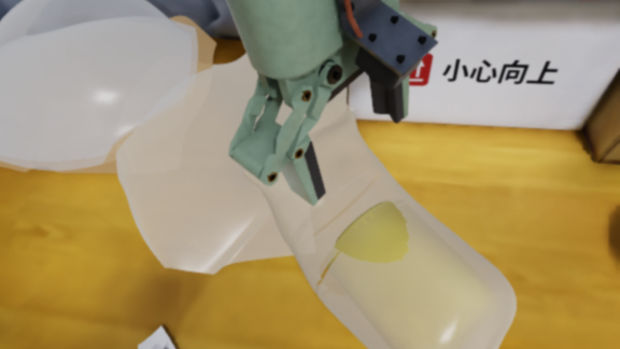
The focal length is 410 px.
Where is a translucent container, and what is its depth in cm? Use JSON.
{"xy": [383, 292], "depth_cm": 25.4}
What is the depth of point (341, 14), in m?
0.18
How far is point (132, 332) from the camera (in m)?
0.32
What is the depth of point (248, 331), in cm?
31.3
